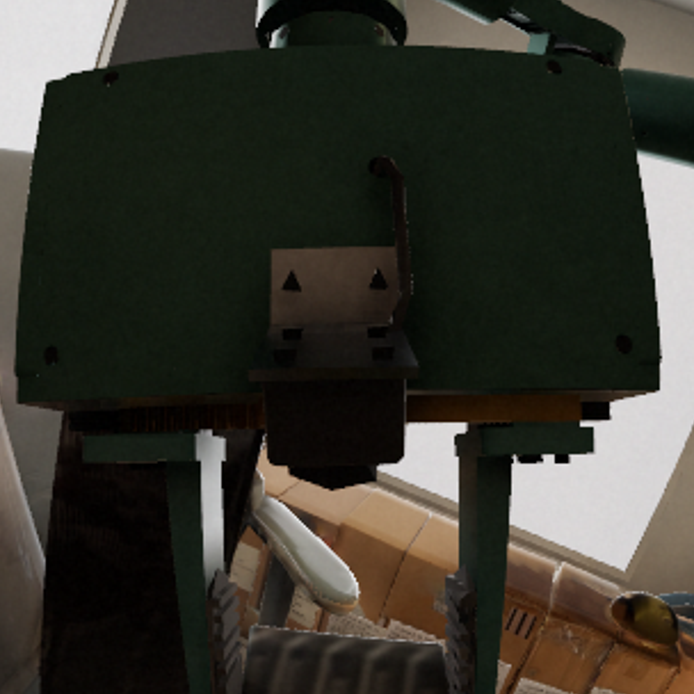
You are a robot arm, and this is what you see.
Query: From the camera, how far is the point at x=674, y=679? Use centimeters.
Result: The distance from the camera to the point at x=674, y=679 is 125.5 centimeters.
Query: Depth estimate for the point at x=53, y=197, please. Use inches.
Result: The point at x=53, y=197 lies at roughly 5.6 inches from the camera.
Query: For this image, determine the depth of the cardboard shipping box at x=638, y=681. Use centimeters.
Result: The cardboard shipping box at x=638, y=681 sits 128.7 centimeters from the camera.
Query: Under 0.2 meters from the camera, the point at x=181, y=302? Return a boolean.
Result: True
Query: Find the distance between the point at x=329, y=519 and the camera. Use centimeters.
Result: The depth of the point at x=329, y=519 is 155.6 centimeters.
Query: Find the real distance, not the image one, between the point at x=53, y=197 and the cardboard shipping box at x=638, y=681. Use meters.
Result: Measured in 3D, the distance from the point at x=53, y=197 to the cardboard shipping box at x=638, y=681 is 1.625 meters.
